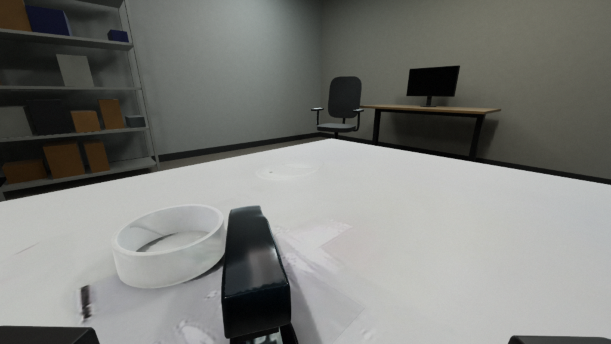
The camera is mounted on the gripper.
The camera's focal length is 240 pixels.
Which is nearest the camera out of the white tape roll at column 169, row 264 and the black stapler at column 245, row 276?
The nearer to the camera, of the white tape roll at column 169, row 264 and the black stapler at column 245, row 276, is the black stapler.
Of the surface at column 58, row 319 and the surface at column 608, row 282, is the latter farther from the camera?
yes
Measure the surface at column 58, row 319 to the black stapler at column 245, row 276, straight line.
The surface at column 58, row 319 and the black stapler at column 245, row 276 sit about 161 mm from each other.
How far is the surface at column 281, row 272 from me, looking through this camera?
In camera coordinates, the surface at column 281, row 272 has a depth of 136 mm.
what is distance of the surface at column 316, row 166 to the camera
By my estimate, the surface at column 316, row 166 is 541 mm from the camera.
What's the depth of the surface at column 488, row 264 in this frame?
Looking through the camera, the surface at column 488, row 264 is about 234 mm away.
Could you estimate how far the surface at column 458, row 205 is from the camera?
From where the picture was taken, the surface at column 458, row 205 is about 356 mm away.
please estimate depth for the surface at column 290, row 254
Looking through the camera, the surface at column 290, row 254 is about 247 mm away.
